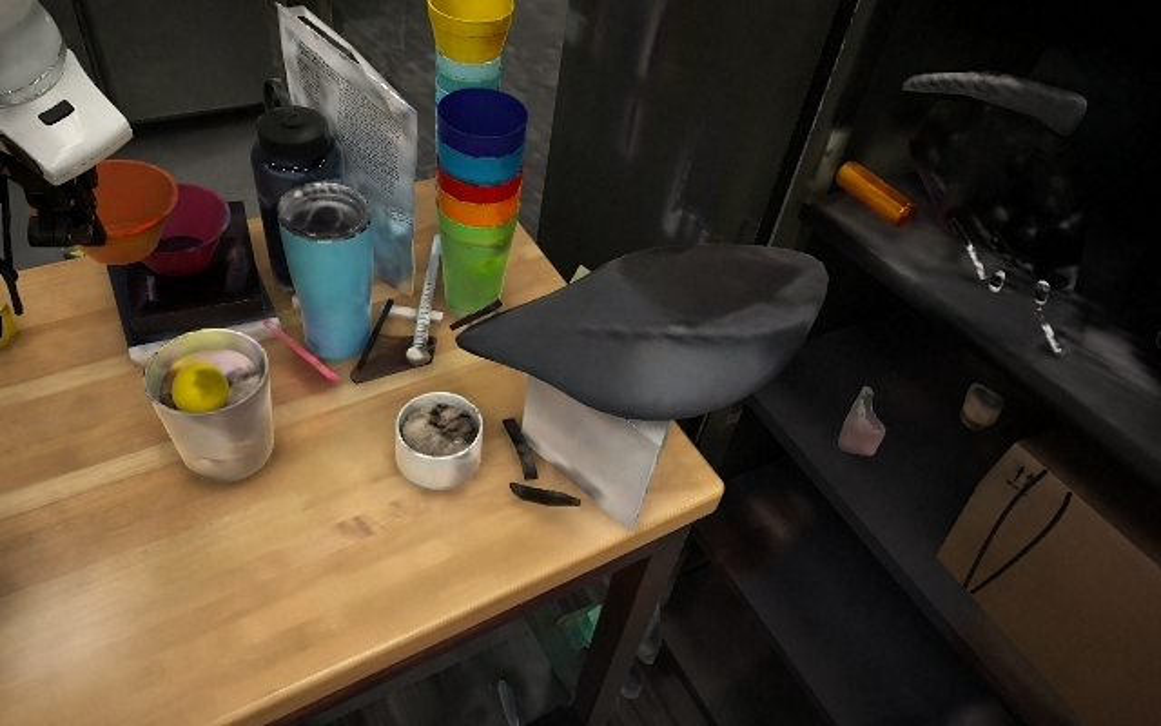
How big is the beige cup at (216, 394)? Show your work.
True size ≈ 14.3 cm
Edges: (186, 334), (255, 471)
Apparent size = √((255 - 186)² + (471 - 334)²) = 153 px
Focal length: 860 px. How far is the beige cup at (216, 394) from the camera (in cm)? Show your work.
Depth = focal length · true size / apparent size = 860 · 14.3 / 153 = 80.4 cm
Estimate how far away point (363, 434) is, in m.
0.88
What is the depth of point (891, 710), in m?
1.39
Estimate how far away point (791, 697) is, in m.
1.78
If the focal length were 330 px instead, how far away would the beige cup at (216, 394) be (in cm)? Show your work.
Depth = focal length · true size / apparent size = 330 · 14.3 / 153 = 30.8 cm
